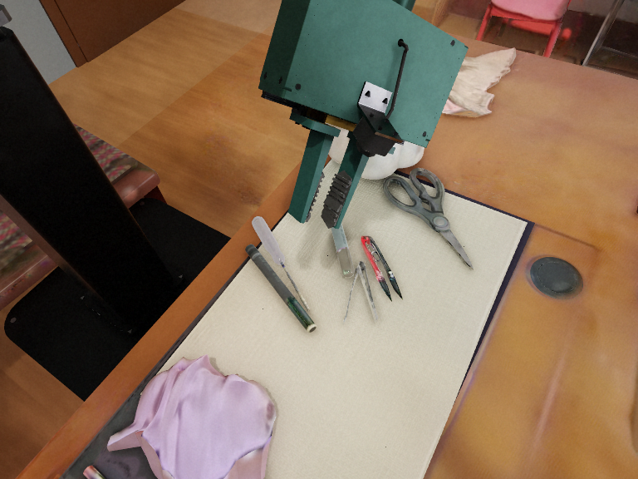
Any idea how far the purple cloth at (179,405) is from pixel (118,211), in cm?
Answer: 47.1 centimetres
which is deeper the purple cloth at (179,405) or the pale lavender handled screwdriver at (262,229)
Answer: the pale lavender handled screwdriver
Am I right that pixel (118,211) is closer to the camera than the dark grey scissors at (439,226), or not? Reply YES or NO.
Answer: NO
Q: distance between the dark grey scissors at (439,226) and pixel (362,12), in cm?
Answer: 34.6 centimetres
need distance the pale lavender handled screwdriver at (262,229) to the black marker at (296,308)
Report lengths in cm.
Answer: 12.8 centimetres
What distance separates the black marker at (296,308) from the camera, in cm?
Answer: 51.9 centimetres
